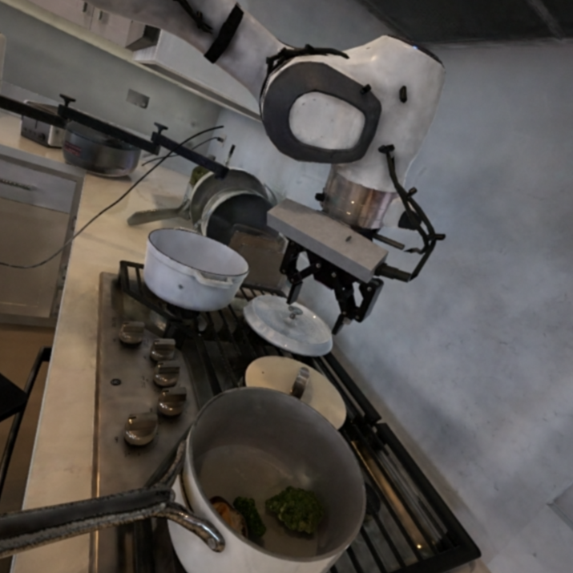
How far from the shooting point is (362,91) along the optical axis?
0.31m

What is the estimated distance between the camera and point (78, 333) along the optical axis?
64.2cm

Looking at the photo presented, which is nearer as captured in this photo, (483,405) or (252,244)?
(483,405)

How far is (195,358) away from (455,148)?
2.307 feet

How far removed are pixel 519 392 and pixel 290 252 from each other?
431 millimetres

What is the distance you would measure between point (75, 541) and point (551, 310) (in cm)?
69.6

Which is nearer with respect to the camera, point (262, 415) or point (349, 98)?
point (349, 98)

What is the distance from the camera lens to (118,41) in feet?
5.29

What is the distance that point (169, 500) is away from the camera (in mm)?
297

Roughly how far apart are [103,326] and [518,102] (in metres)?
0.88

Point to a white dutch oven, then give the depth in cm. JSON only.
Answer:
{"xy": [199, 273], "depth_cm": 70.6}

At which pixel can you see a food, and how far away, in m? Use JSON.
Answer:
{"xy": [291, 500], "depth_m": 0.413}

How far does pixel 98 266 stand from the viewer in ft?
2.86

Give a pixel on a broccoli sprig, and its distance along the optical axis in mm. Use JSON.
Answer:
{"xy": [249, 518], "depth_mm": 373}

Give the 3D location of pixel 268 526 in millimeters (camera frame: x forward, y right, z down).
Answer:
(415, -22, 281)

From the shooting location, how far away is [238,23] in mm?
370

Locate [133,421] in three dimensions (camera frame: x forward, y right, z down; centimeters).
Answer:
(47.1, -20.5, 18.0)

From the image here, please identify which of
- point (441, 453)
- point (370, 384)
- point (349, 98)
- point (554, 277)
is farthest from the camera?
point (370, 384)

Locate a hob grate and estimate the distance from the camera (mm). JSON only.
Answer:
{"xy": [433, 567], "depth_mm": 470}

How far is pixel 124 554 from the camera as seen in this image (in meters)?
0.38

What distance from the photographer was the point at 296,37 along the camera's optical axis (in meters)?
0.76
